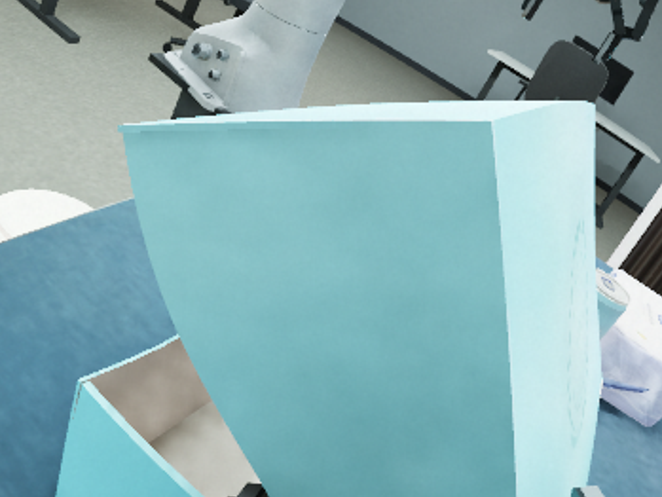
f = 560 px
> How far is the surface at <277, 139> from me, looking through this camera?
A) 21.5 cm
B) 3.2 cm
C) 6.1 cm
D) 11.4 cm
D
> Checking: how far is the surface at <277, 139> from the surface at <202, 179>?
A) 1.1 cm
B) 2.3 cm
C) 10.8 cm
D) 5.0 cm
B
> quick q: the surface at <378, 387> under 30 cm from the cam?
A) Yes
B) No
A
